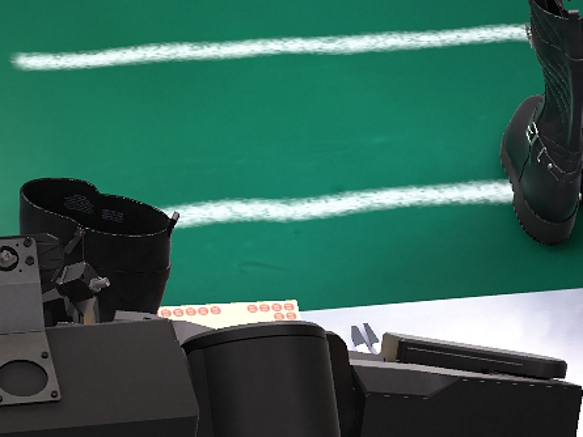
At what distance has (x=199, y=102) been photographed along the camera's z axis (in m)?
3.045

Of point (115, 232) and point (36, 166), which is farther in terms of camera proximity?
point (36, 166)

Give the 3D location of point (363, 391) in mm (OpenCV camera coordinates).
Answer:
(59, 142, 2035)

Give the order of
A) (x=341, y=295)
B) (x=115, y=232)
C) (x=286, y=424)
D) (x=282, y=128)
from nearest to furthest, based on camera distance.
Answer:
(x=286, y=424) < (x=115, y=232) < (x=341, y=295) < (x=282, y=128)

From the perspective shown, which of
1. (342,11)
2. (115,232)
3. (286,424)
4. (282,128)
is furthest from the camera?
(342,11)

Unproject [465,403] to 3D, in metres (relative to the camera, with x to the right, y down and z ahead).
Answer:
(0.150, 0.159, 2.139)

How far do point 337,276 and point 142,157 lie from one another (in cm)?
29.1

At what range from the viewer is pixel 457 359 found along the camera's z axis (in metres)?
2.227

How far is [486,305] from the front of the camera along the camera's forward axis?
9.202ft

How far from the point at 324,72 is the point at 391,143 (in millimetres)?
150

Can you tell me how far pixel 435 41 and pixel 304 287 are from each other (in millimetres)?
517

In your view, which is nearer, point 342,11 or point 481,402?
point 481,402

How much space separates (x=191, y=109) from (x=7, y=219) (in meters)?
0.310

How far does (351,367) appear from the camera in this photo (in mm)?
2046

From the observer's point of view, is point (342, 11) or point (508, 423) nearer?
point (508, 423)

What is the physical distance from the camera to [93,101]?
3021 millimetres

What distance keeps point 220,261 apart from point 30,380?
0.939 meters

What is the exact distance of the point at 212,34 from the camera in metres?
3.151

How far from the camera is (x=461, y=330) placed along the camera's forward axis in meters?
2.769

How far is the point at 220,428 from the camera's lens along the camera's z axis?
1.948 metres

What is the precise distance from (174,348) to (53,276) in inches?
4.48

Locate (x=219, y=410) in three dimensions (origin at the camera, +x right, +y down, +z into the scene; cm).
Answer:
(-5.6, 15.0, 195.1)

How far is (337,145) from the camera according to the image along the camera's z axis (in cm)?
301.7
